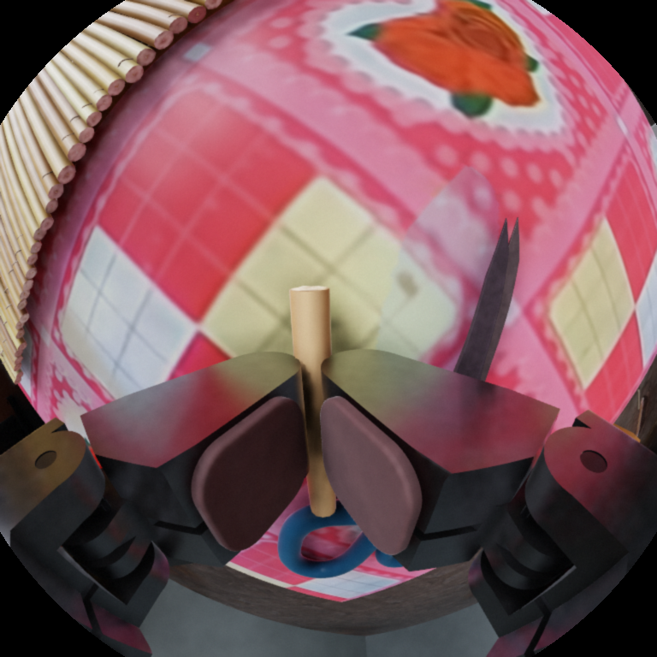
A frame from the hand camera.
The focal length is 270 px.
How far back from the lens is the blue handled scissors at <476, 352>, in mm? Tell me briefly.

73mm from the camera.

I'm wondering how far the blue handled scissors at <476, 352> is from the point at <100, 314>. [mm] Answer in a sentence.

The distance is about 136mm.

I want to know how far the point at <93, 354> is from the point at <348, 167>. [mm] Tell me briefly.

About 123mm, straight-line.

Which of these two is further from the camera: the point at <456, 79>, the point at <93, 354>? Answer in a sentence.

The point at <93, 354> is deeper.

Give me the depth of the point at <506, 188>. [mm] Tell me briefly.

66mm from the camera.

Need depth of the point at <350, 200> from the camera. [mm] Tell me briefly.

69mm from the camera.

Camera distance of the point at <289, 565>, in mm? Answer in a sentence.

Its depth is about 102mm.

